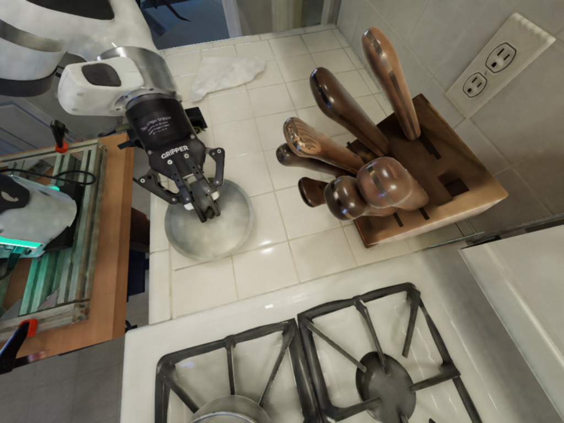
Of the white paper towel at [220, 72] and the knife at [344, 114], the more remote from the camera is the white paper towel.
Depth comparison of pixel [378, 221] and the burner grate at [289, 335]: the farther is the burner grate at [289, 335].
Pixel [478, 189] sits 14.6 centimeters from the camera.
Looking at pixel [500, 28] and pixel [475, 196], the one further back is pixel [500, 28].
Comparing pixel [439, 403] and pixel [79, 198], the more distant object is pixel [79, 198].
